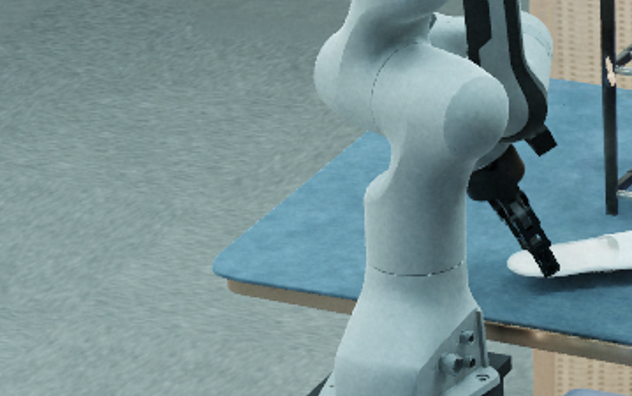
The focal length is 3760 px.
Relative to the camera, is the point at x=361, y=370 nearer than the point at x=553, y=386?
yep
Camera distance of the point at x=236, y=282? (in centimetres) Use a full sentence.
The point at x=236, y=282 is at a depth of 450cm.
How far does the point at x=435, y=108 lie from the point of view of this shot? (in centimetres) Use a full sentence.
Relative to the camera, the point at x=435, y=108 sits at a depth of 397cm.
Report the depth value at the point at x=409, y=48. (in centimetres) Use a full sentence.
The camera is separated from the point at x=409, y=48 by 404cm.
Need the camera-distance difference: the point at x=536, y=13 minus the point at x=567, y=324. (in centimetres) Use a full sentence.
The depth gap between the point at x=567, y=324 and the farther point at x=536, y=13 is 85cm.
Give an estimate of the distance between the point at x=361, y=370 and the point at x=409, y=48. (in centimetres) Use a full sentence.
The segment joining the point at x=361, y=370 and the point at x=409, y=48 has a length of 35cm.
